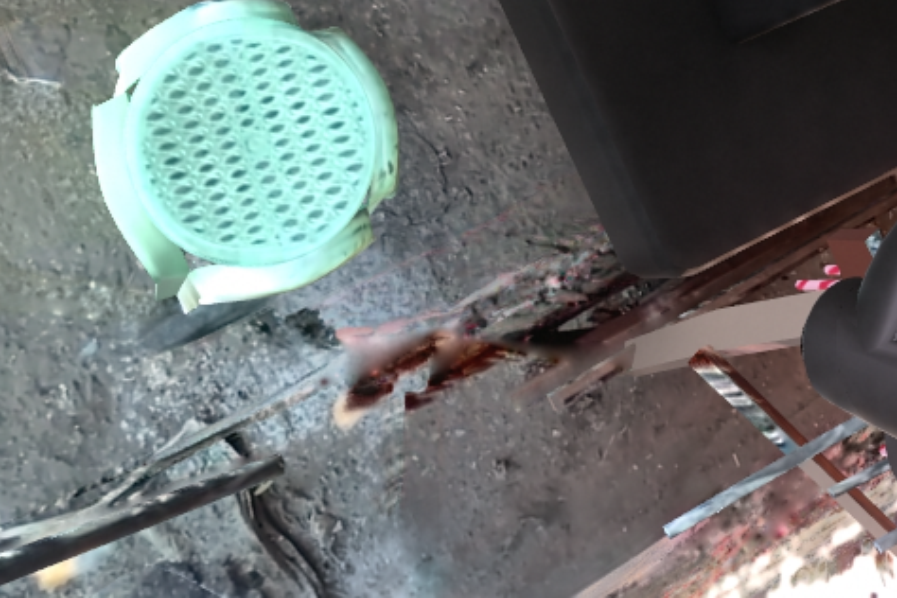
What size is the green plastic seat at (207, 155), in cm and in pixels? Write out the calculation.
Real size ≈ 32.7 cm
Edges: (100, 183), (395, 109)
Apparent size = √((395 − 100)² + (183 − 109)²) = 304 px
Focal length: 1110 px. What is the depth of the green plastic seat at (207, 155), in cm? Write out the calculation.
Distance = focal length × real size / apparent size = 1110 × 32.7 / 304 = 119.4 cm
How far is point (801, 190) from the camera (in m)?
1.490
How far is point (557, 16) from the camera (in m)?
1.469
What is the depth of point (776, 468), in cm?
98.7
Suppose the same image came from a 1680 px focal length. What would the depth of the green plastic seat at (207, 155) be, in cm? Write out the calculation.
Distance = focal length × real size / apparent size = 1680 × 32.7 / 304 = 180.7 cm
